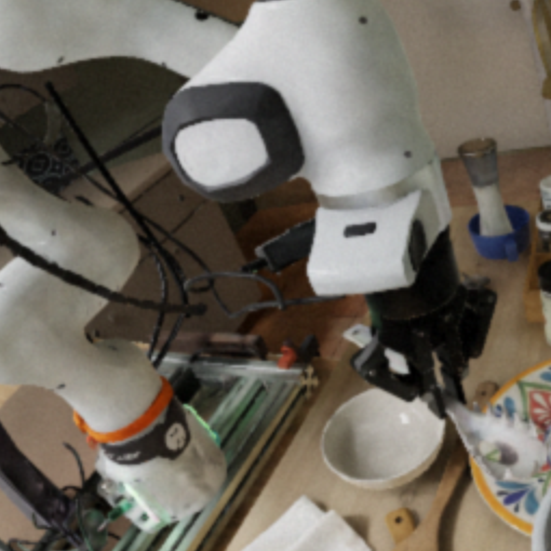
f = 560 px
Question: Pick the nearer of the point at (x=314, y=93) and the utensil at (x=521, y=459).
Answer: the point at (x=314, y=93)

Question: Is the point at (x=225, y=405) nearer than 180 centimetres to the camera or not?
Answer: yes

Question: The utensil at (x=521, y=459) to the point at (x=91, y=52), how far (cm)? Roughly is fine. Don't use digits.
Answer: forty-eight centimetres

